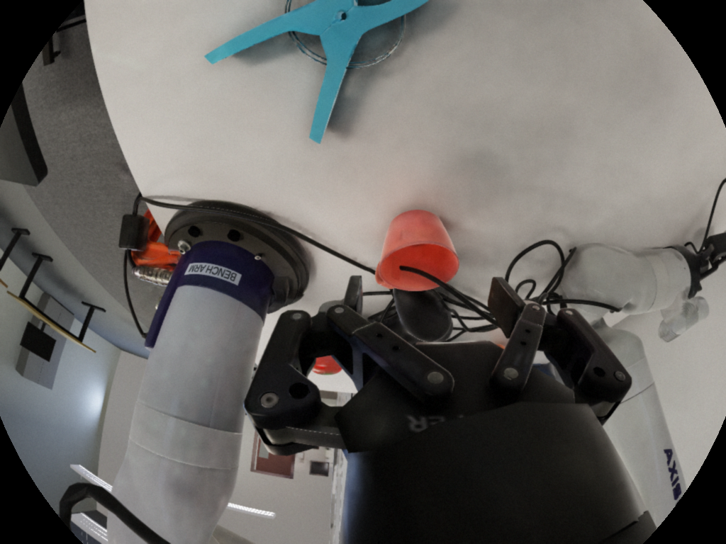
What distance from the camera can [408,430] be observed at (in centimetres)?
6.4

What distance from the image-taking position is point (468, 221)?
20.2cm

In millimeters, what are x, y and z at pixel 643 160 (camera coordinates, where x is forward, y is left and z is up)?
(118, -227, 90)

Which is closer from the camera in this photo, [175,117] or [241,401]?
[175,117]

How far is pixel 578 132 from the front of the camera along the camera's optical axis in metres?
0.12

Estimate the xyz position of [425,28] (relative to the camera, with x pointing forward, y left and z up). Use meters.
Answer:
(0.092, -0.031, 0.120)

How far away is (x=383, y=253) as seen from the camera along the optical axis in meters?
0.19

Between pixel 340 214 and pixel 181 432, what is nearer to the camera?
pixel 181 432

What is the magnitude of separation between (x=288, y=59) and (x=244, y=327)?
7.37 inches

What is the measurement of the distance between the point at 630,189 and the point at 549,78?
141 mm

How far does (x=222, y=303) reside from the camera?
18.6 centimetres

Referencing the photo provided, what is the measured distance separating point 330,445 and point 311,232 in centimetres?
17.7

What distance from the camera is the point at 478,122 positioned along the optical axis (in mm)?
133

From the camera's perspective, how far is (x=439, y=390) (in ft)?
0.23

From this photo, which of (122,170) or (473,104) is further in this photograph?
(122,170)

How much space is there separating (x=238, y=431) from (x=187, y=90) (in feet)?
0.78

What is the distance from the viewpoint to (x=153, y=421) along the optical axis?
0.12 metres

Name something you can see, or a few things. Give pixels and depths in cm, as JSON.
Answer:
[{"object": "blue plastic clamp", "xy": [303, 20], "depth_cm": 7.6}]
